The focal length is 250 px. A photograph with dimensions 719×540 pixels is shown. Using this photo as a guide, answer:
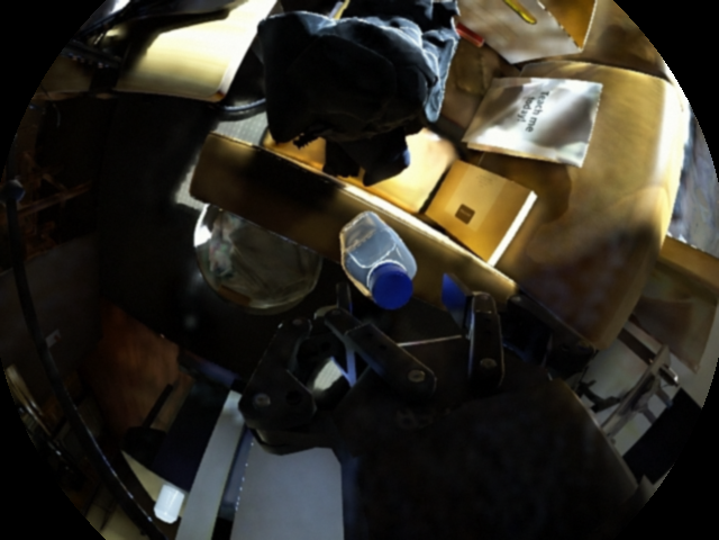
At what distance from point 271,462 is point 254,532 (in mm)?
394

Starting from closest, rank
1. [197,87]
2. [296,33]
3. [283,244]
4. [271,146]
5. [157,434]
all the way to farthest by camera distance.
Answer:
1. [296,33]
2. [197,87]
3. [271,146]
4. [283,244]
5. [157,434]

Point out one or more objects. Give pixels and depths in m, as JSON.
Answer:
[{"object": "water bottle", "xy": [369, 236], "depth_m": 0.222}, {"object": "brown package", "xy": [469, 198], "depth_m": 0.492}, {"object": "round bin", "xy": [254, 307], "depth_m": 0.789}, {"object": "white rectangular sheet", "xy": [510, 127], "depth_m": 0.412}, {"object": "wooden chair", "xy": [87, 188], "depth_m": 0.783}, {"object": "dark crumpled garment", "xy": [372, 71], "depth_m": 0.164}]

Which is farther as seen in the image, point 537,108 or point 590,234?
point 537,108

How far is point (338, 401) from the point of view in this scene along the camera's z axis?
1.40m

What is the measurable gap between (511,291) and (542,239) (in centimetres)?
11.1

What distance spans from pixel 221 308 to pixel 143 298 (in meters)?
0.55

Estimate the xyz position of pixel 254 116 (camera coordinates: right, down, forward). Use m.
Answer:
(-0.428, -0.625, 0.848)

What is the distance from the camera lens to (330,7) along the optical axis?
2.228 feet

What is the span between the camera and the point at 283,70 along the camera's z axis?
22.9cm

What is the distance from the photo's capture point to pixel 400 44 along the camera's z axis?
175mm

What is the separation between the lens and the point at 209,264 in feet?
2.55

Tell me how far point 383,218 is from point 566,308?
1.093ft

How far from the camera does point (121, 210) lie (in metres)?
0.90

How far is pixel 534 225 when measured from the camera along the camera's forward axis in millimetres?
379

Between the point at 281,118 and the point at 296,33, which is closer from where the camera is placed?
the point at 296,33

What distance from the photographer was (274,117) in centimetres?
28.8

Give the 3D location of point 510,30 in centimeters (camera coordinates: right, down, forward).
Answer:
(35.5, -56.1, 33.1)
